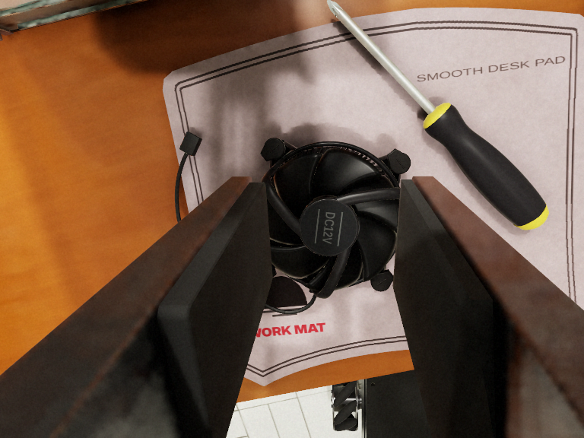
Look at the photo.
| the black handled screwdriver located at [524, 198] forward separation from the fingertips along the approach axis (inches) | 5.5 |
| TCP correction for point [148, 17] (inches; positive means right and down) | [-4.7, -2.4] |
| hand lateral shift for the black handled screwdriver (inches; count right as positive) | 4.5 |
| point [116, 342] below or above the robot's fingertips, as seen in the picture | below |
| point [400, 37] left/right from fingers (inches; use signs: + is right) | 1.6 |
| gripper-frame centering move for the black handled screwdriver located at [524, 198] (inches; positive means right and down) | [4.5, 1.6] |
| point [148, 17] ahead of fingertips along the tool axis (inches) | 7.4 |
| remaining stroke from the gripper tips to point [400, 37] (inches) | 7.2 |
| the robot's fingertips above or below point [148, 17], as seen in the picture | below |
